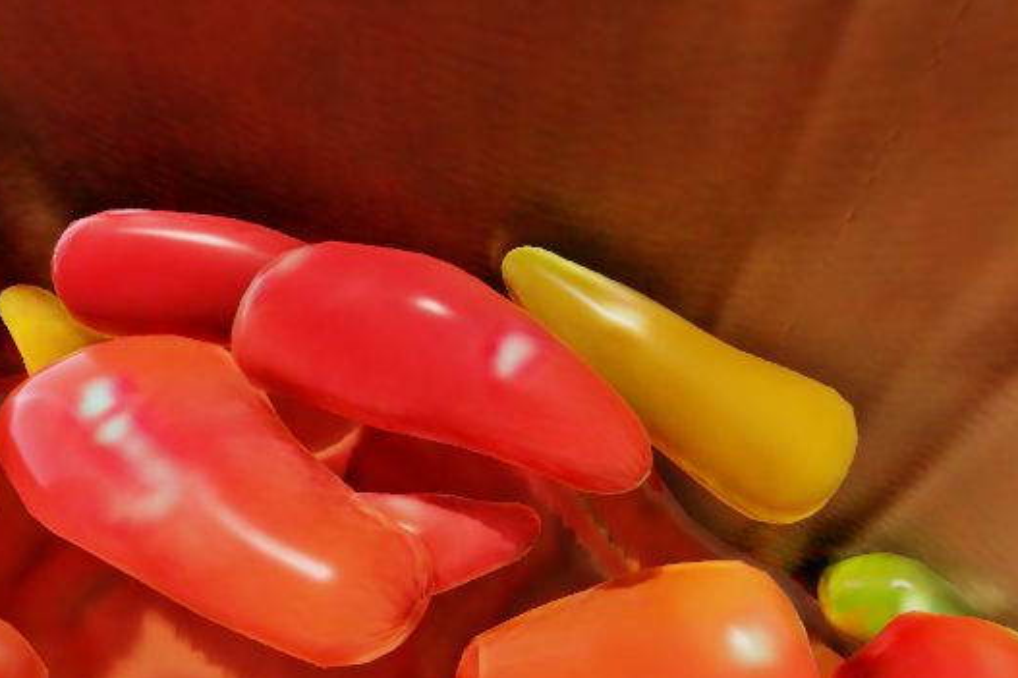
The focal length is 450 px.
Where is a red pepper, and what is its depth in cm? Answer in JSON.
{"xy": [362, 315], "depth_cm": 7.5}
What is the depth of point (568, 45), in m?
0.085
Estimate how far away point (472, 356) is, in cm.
7.1
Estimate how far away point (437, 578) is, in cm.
8.1
